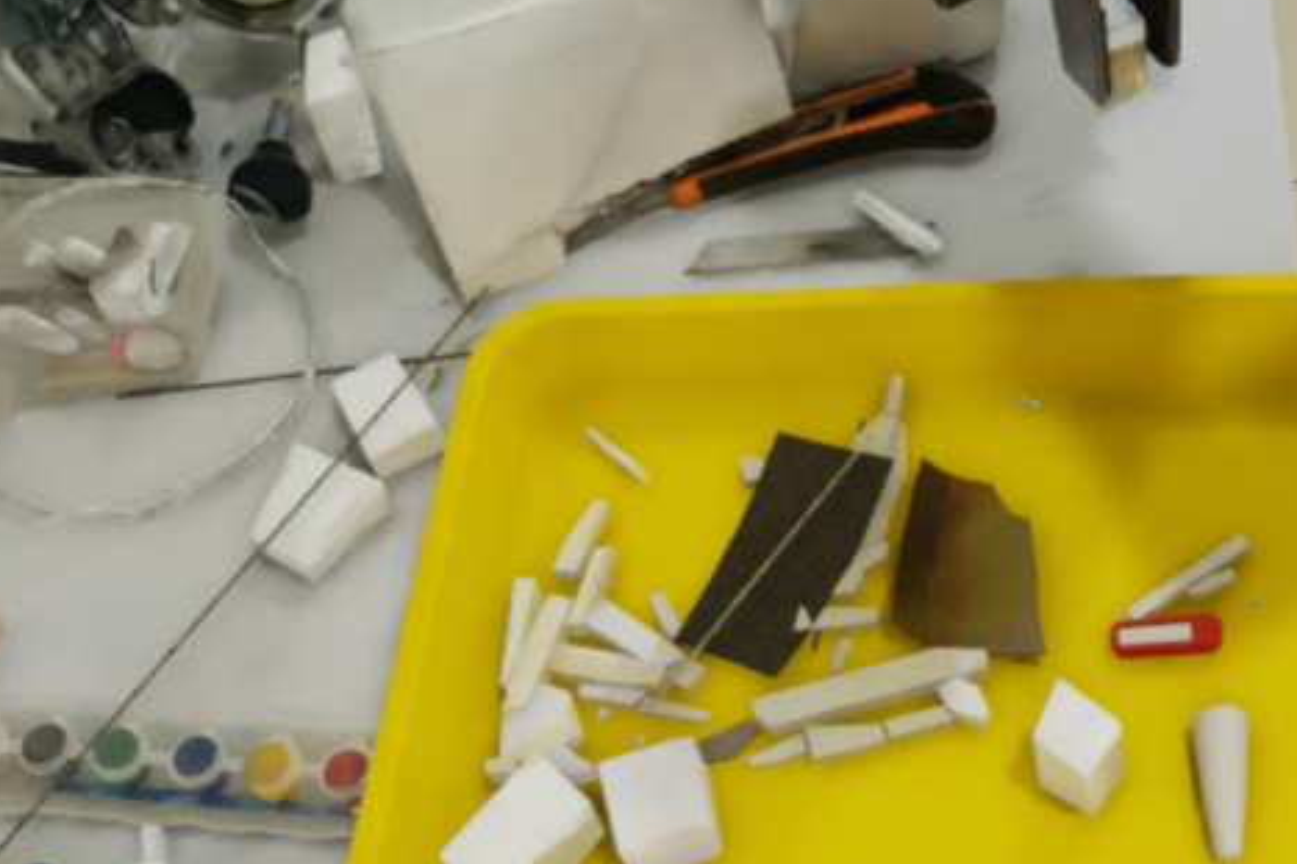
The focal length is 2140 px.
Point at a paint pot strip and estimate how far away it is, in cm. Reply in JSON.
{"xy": [262, 770], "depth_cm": 73.7}
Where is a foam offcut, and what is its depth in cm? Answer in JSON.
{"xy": [562, 723], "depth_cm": 74.5}
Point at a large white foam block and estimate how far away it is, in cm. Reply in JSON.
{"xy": [487, 45], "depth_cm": 87.3}
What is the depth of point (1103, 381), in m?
0.809
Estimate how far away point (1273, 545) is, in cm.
75.9
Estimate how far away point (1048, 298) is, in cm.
79.6
